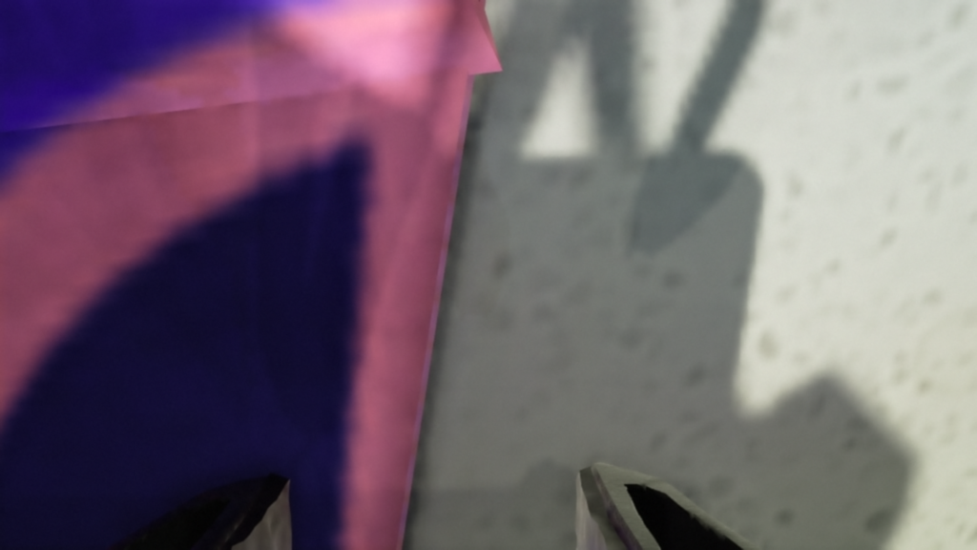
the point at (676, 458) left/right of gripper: right
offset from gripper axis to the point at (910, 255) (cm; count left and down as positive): (-6, -2)
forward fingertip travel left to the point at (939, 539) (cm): 5
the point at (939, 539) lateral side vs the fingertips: right
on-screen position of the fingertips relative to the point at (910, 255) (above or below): below
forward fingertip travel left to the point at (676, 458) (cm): 4
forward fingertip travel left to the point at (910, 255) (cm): 3
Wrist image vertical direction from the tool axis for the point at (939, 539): down
